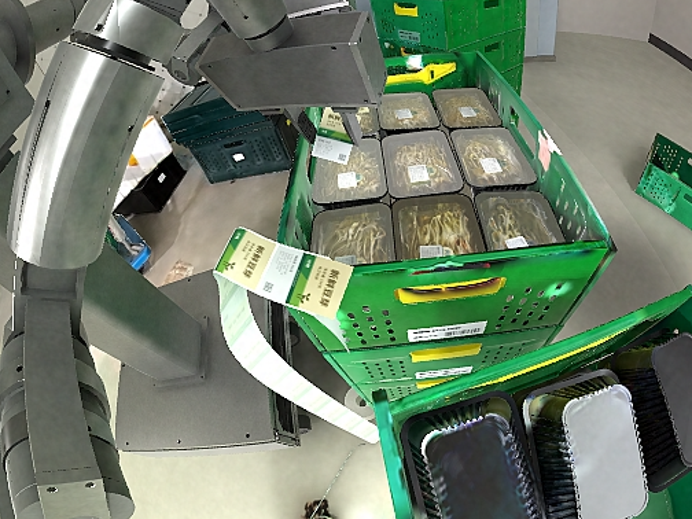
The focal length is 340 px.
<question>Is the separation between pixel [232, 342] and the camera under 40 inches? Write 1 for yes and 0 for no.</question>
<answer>1</answer>
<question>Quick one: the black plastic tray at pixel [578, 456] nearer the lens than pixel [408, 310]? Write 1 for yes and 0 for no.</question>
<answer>1</answer>
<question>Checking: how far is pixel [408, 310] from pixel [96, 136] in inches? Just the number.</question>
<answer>14.4</answer>
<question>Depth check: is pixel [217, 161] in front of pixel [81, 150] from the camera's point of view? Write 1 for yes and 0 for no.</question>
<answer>0</answer>
